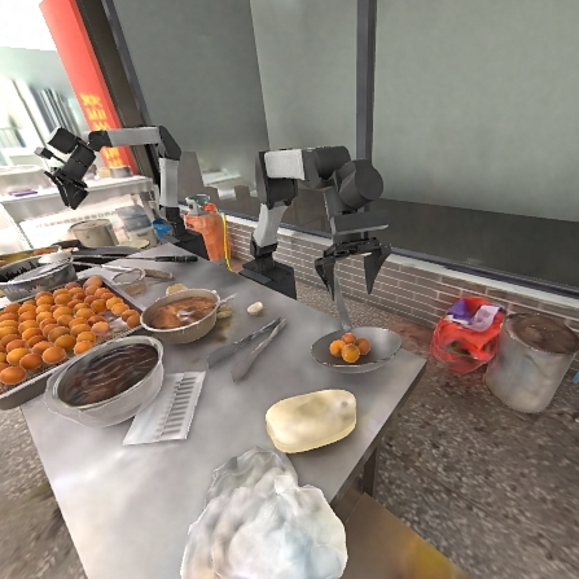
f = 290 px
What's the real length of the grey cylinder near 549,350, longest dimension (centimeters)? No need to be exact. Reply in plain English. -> It measures roughly 48 centimetres.
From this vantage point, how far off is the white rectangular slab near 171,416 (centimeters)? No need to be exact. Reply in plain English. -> I'd estimate 54 centimetres.
